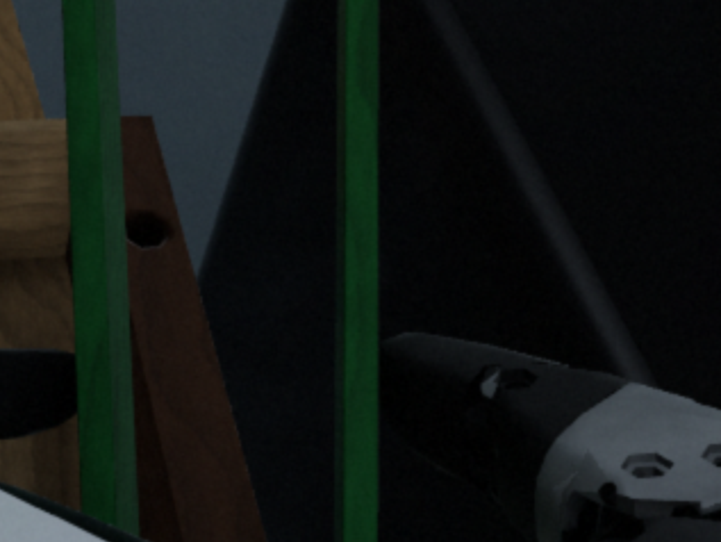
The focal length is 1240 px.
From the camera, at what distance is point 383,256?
31.2 centimetres

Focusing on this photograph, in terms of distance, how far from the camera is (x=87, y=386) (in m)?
0.140

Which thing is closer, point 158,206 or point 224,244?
point 158,206

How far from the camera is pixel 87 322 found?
5.55 inches

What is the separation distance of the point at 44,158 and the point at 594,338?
0.378 feet

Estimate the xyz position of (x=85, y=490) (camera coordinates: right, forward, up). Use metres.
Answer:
(-0.031, 0.138, -0.025)

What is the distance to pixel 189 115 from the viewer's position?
1.317 m

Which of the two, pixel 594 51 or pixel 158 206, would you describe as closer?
pixel 158 206

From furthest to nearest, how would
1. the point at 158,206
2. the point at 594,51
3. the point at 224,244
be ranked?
the point at 224,244 > the point at 594,51 > the point at 158,206

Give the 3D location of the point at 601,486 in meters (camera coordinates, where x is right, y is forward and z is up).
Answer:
(0.021, 0.110, -0.019)

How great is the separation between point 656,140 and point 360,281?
154mm

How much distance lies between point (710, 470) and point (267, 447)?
11.90 inches

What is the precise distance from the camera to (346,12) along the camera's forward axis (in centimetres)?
14.9

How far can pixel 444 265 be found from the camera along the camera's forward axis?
11.20 inches

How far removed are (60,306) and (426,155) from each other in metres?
0.090

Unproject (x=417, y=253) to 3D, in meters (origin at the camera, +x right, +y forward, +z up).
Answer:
(0.013, 0.296, 0.004)

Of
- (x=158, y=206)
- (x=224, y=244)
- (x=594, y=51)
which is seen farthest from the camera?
(x=224, y=244)

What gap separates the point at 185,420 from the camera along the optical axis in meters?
0.212

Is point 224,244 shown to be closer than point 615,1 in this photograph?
No

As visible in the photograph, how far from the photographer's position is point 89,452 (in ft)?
0.455

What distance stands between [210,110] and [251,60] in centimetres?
9.9

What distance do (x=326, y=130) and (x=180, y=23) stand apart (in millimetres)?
1107

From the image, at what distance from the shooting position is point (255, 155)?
15.13 inches
